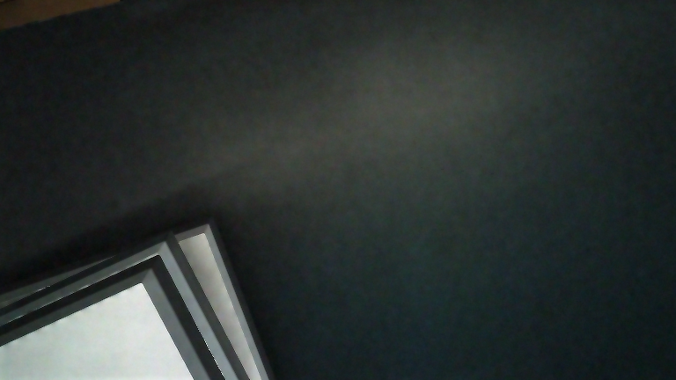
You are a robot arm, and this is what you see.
How far away does pixel (77, 378) sit from the point where this was shot? -> 18.6 cm
Pixel (102, 272) — depth? -> 21.4 cm
What distance separates pixel (223, 288) from the camera? -> 23.4 cm
Say the depth of pixel (73, 274). -> 23.6 cm
What's the difference between how far pixel (186, 256) is and how far pixel (92, 310) is from the camera? -> 4.9 cm
How long would a straight line from pixel (73, 274) to pixel (77, 378) be? -> 5.7 cm
Compute the depth of pixel (194, 346) in camera coordinates. -> 19.9 cm
